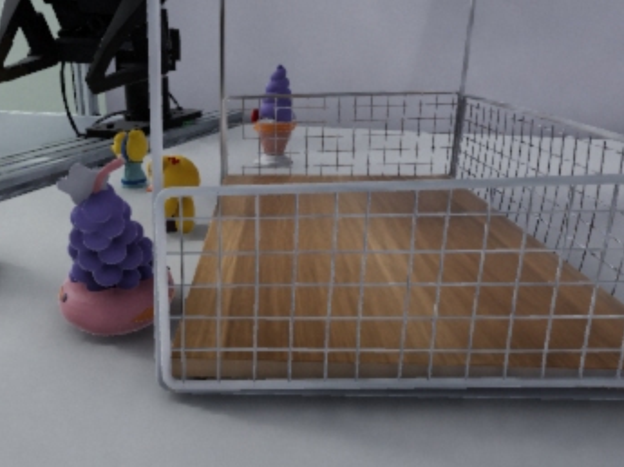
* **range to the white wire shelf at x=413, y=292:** 26.3 cm.
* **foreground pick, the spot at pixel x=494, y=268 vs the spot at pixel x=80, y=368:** The spot at pixel x=80, y=368.
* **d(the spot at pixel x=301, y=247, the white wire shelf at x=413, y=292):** 7.5 cm.
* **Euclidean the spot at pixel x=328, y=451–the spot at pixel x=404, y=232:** 17.9 cm.
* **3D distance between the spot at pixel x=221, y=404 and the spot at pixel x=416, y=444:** 6.8 cm.
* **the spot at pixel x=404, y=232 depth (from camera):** 34.2 cm.
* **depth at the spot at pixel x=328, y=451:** 18.5 cm.
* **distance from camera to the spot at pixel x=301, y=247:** 31.3 cm.
